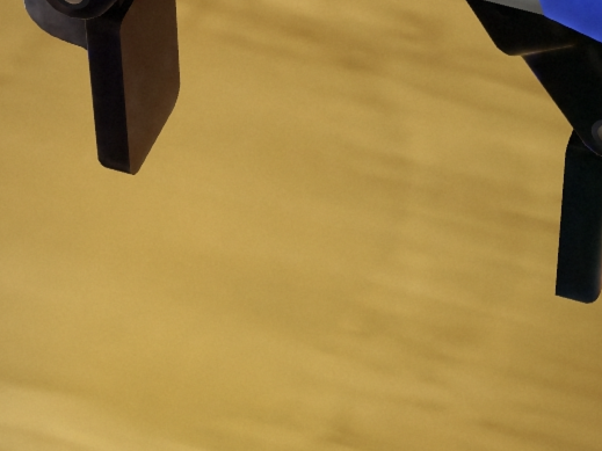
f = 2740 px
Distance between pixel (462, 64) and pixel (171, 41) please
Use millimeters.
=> 316 mm
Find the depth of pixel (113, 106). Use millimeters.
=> 445 mm
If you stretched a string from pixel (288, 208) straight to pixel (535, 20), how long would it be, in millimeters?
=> 364 mm
